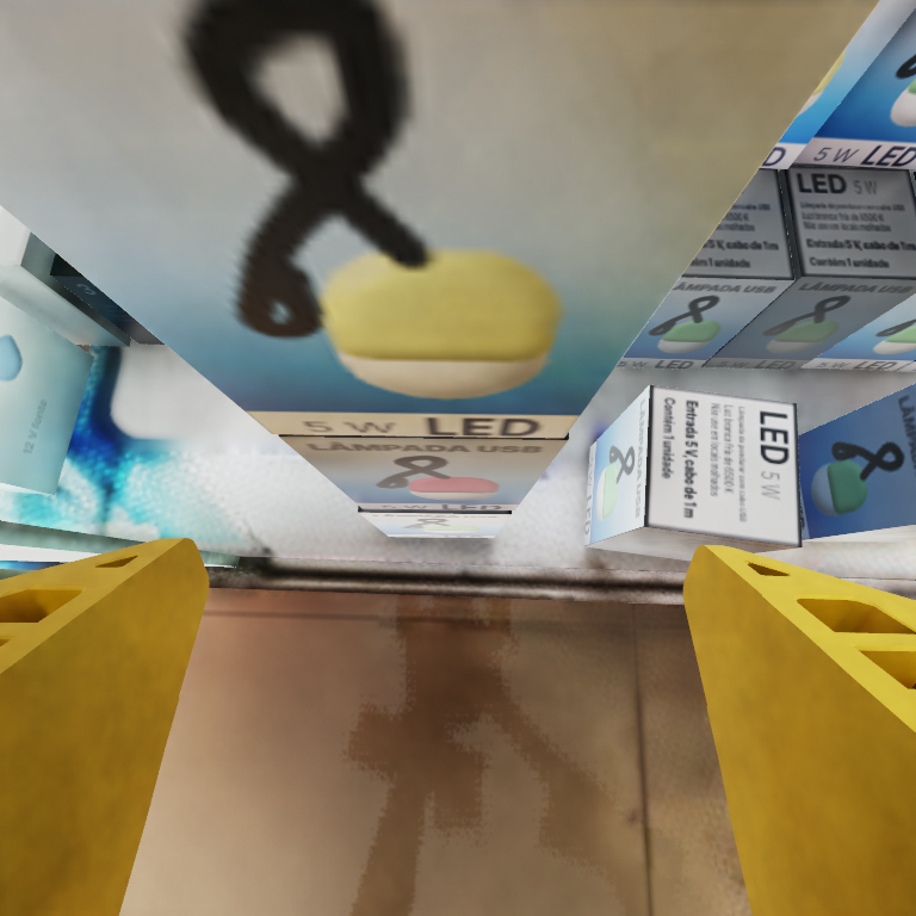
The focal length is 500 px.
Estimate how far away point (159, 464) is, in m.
0.29
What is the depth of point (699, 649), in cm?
9.4
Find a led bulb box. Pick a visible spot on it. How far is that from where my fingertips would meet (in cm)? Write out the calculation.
Where the fingertips would meet: pixel (445, 557), depth ~ 9.8 cm
Led bulb box: pixel (834, 277), depth ~ 22.1 cm
Ahead = object depth - fingertip depth = 22.1 - 9.8 = 12.3 cm
Right of the fingertips ~ 16.9 cm
Down from the fingertips ~ -9.9 cm
Total distance = sqrt(ahead**2 + right**2 + down**2) = sqrt(12.3**2 + 16.9**2 + (-9.9)**2) = 23.1 cm
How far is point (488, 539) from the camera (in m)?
0.28
